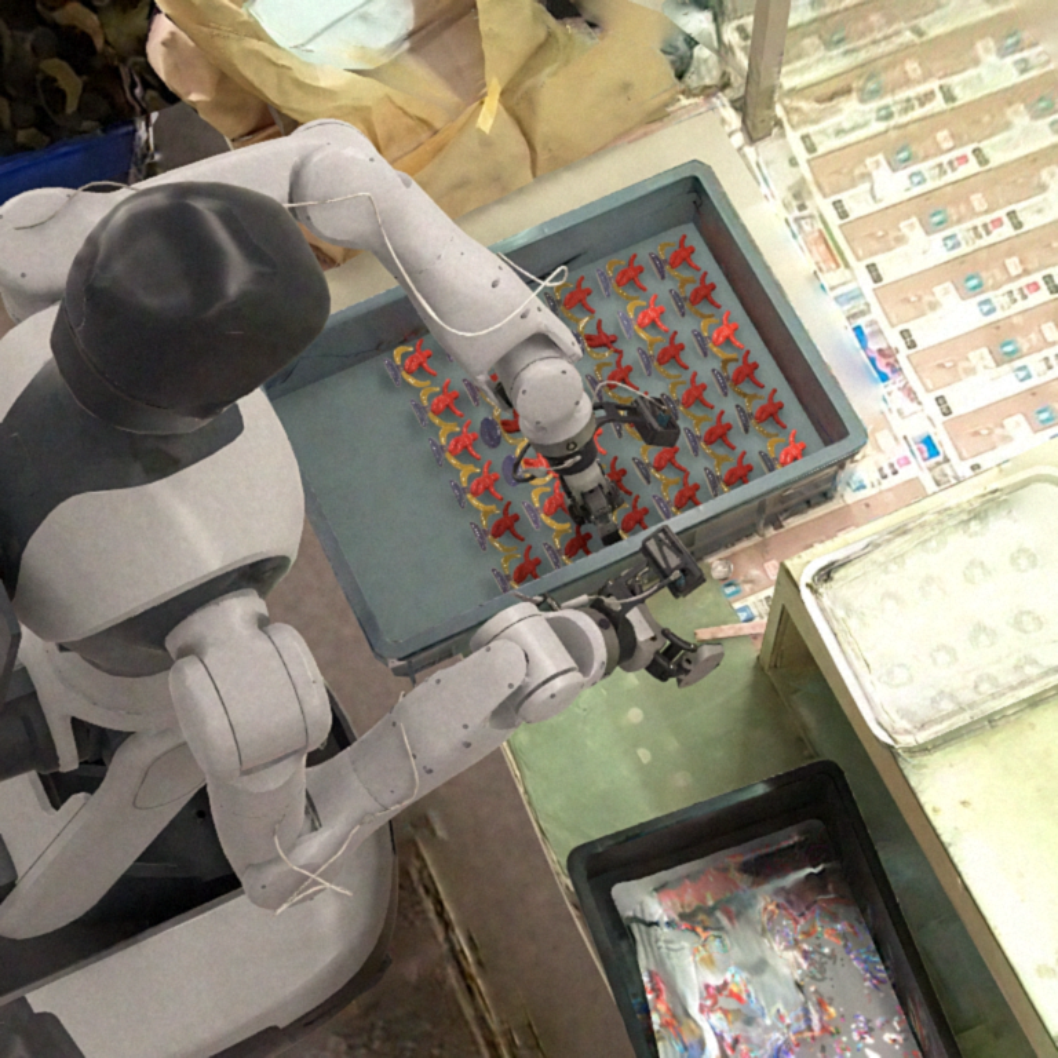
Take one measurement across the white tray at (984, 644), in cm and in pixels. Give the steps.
Physical size ≈ 21.5 cm
Edge pixels: (921, 514), (1003, 706)
Apparent size = sqrt((1003 - 921)^2 + (706 - 514)^2) = 209 px
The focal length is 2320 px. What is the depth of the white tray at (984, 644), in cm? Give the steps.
Distance = focal length * physical size / apparent size = 2320 * 21.5 / 209 = 238.7 cm
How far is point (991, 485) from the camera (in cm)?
236.3
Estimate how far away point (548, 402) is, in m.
2.42
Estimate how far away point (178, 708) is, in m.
2.04
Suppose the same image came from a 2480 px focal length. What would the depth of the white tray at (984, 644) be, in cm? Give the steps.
Distance = focal length * physical size / apparent size = 2480 * 21.5 / 209 = 255.1 cm
